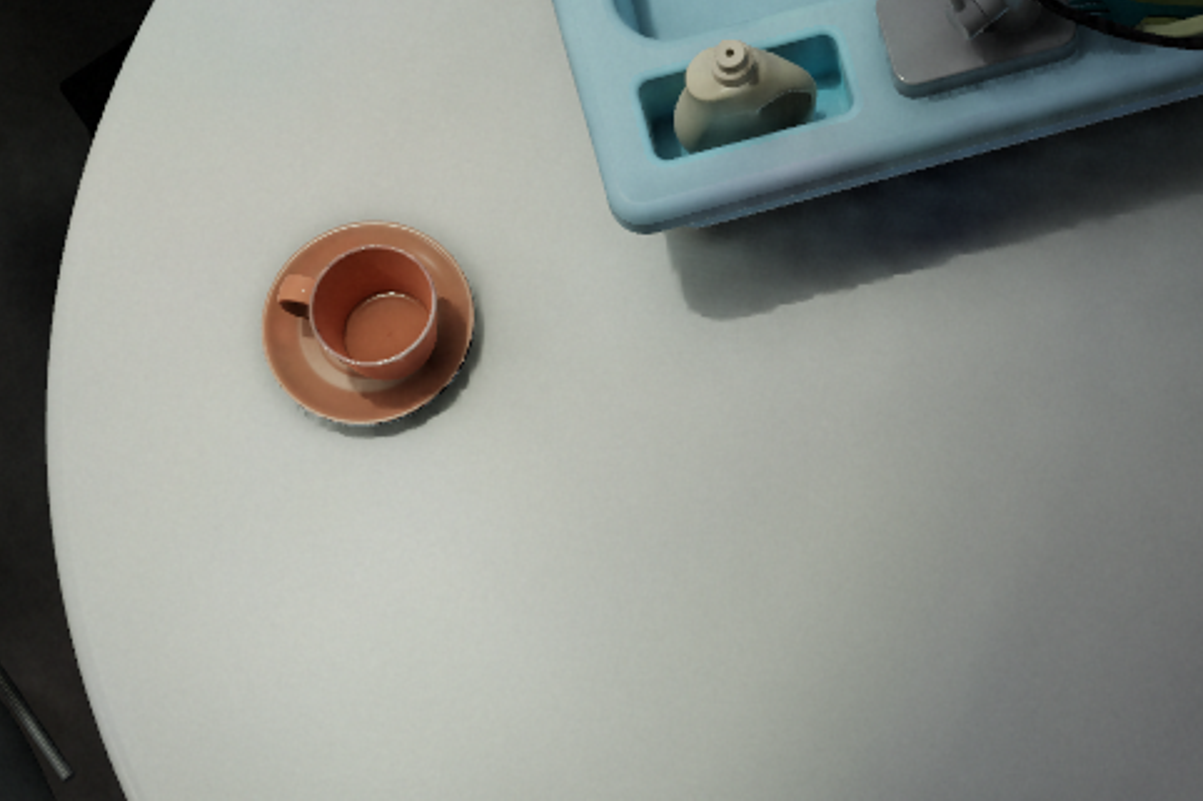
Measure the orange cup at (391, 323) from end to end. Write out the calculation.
Physical span ≈ 6.3 cm
Edges: (329, 264), (428, 358)
Span in pixels = √((428 - 329)² + (358 - 264)²) = 137 px
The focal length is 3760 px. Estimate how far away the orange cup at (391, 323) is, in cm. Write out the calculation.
Depth = focal length × physical span / span in pixels = 3760 × 6.3 / 137 = 172.9 cm
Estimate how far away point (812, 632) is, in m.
1.689
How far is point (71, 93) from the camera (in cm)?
288.3
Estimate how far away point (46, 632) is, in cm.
283.9
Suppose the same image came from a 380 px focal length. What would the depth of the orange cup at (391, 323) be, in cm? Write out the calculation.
Depth = focal length × physical span / span in pixels = 380 × 6.3 / 137 = 17.5 cm
